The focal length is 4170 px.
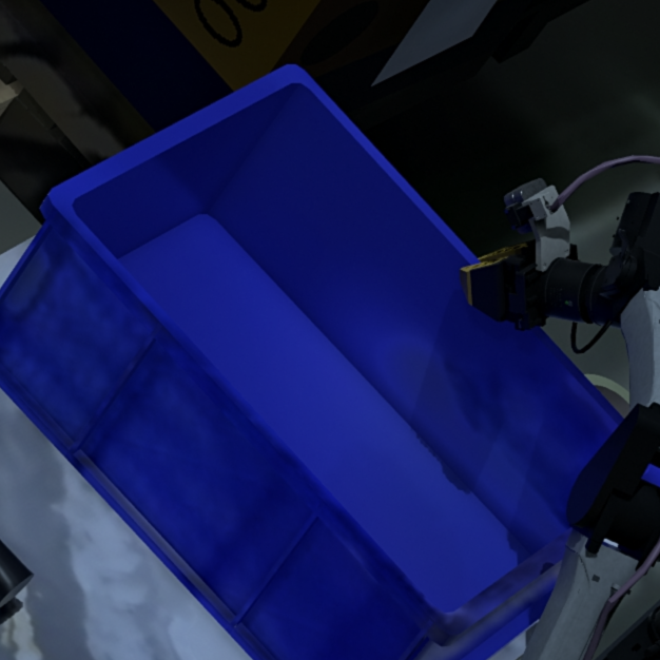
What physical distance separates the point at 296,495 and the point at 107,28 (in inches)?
56.65

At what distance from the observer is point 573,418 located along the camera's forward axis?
13.121ft

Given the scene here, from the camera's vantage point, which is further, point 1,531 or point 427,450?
point 427,450

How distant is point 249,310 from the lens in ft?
13.493

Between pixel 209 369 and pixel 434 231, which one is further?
pixel 434 231

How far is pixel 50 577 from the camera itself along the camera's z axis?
3764 millimetres

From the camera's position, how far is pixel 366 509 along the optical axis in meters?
4.013

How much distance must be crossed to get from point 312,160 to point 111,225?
0.786ft

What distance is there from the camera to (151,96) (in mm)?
5041

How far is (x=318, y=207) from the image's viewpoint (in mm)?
4092

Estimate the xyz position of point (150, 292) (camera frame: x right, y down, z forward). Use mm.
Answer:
(-175, -36, 4056)

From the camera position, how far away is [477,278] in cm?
396.7

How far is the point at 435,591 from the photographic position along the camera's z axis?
157.00 inches

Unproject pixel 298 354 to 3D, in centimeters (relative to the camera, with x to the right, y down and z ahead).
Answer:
(-3.1, 2.4, 410.8)

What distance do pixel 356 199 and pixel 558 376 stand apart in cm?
26.7

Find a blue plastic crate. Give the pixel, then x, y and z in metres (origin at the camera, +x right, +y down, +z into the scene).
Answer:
(228, 278), at (-0.101, -0.051, 4.127)

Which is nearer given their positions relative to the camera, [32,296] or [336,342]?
[32,296]

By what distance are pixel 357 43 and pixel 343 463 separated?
114.1cm
